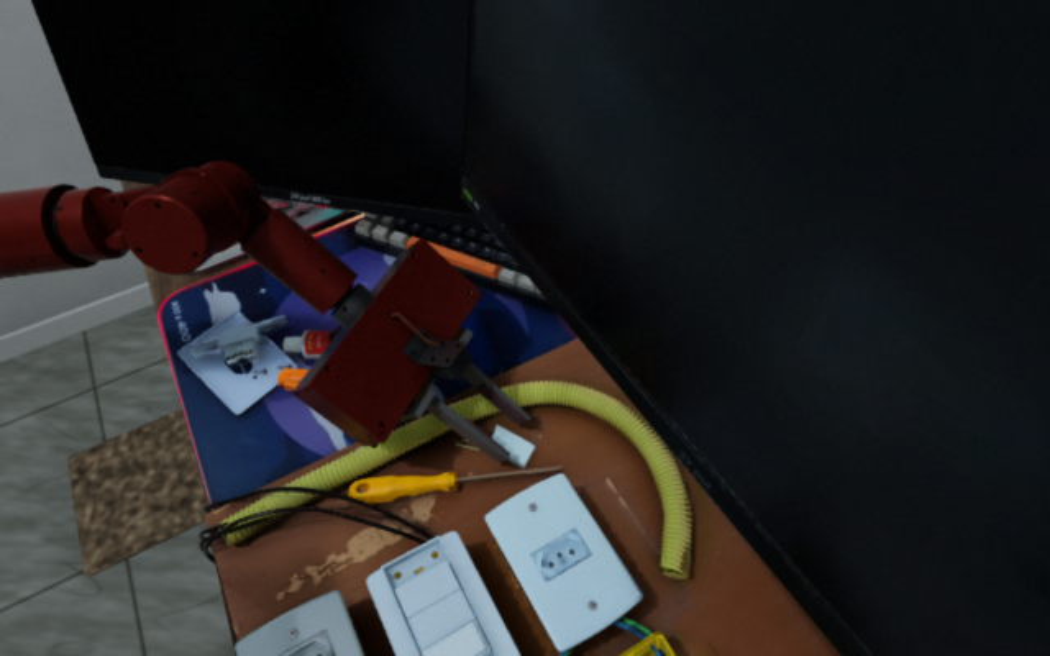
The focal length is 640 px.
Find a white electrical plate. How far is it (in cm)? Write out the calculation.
Pixel: (427, 615)
Opposite edges: (388, 640), (486, 591)
Size in the image = √((486 - 388)² + (640 - 591)²) = 110 px
True size ≈ 7.7 cm
Distance = focal length × true size / size in the image = 640 × 7.7 / 110 = 44.8 cm
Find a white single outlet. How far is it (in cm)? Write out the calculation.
Pixel: (556, 553)
Opposite edges: (521, 491), (603, 628)
Size in the image = √((603 - 521)² + (628 - 491)²) = 160 px
True size ≈ 11.9 cm
Distance = focal length × true size / size in the image = 640 × 11.9 / 160 = 47.6 cm
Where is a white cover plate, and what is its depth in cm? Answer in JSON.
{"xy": [256, 389], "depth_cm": 66.2}
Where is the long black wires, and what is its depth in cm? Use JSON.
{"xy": [332, 512], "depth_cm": 50.4}
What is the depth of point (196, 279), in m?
0.76
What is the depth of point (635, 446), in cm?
60.9
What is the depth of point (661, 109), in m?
0.31
